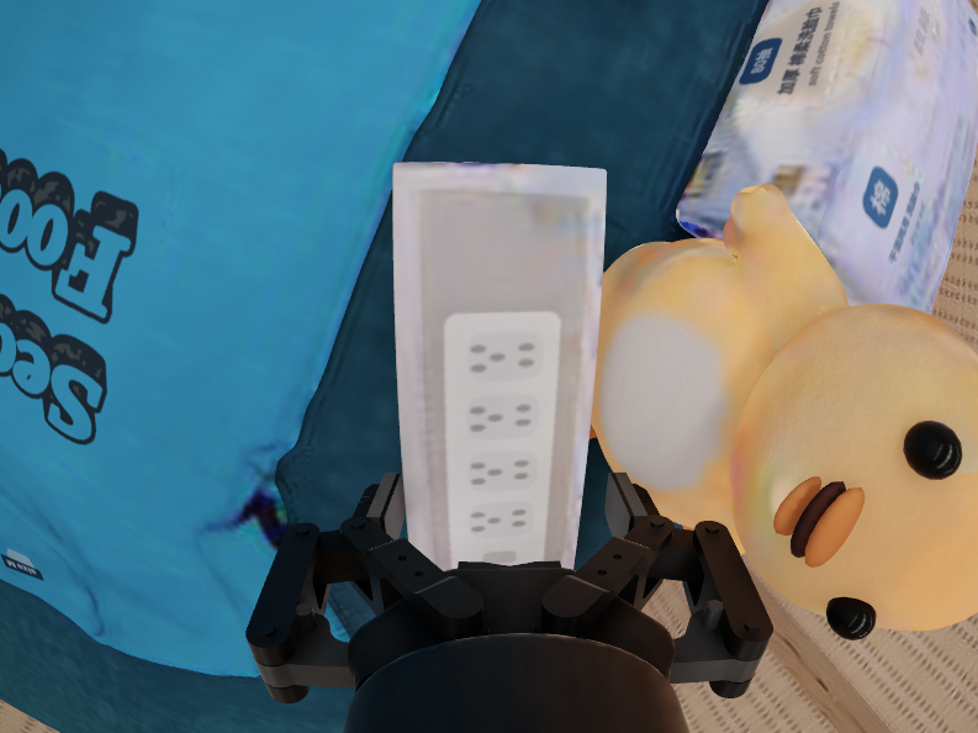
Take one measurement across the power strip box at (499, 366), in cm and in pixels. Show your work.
True size ≈ 7.8 cm
Edge pixels: (396, 366), (595, 366)
Apparent size = 595 − 396 = 199 px
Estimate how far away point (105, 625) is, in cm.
25.5
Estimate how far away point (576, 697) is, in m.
0.07
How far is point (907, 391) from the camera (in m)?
0.08
